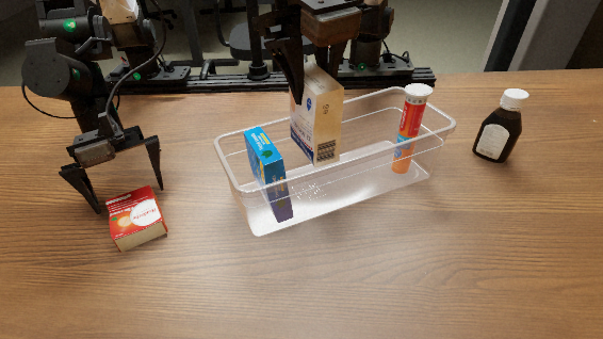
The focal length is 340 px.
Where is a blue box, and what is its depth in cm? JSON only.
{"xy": [273, 168], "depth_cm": 42.0}
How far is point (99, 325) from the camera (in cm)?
40.1
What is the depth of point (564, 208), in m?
0.47
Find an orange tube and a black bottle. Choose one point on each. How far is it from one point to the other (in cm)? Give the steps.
Orange tube: at (408, 116), depth ≈ 47.0 cm
Black bottle: at (504, 117), depth ≈ 49.5 cm
Gap in the image plane ≈ 14.9 cm
Depth gap = 49.5 - 47.0 = 2.5 cm
Distance = sqrt(gap in the image plane^2 + depth gap^2) = sqrt(14.9^2 + 2.5^2) = 15.1 cm
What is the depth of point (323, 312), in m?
0.39
